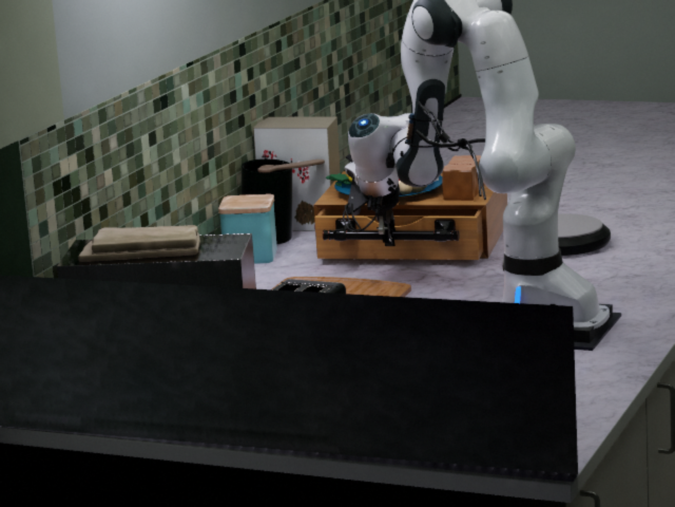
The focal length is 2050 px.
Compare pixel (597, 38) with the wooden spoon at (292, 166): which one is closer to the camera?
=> The wooden spoon at (292, 166).
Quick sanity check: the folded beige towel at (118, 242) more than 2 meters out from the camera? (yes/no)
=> Yes.
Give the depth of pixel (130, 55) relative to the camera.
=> 4.39 meters.
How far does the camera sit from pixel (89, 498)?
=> 3.91 meters.
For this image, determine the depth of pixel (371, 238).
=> 4.62 meters.
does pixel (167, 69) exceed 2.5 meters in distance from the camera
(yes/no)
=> Yes.
